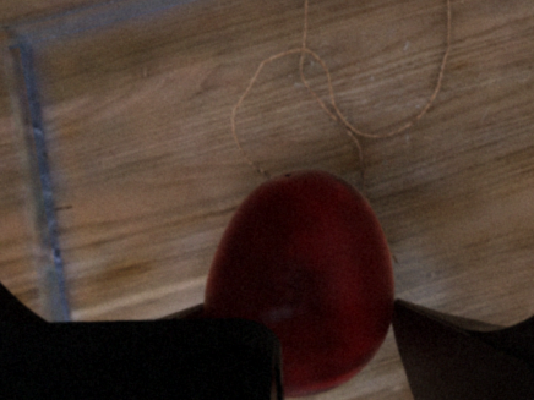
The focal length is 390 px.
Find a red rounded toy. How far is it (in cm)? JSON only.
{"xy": [322, 279], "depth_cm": 12.8}
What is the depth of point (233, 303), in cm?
12.8
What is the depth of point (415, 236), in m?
0.30
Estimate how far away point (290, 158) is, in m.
0.32
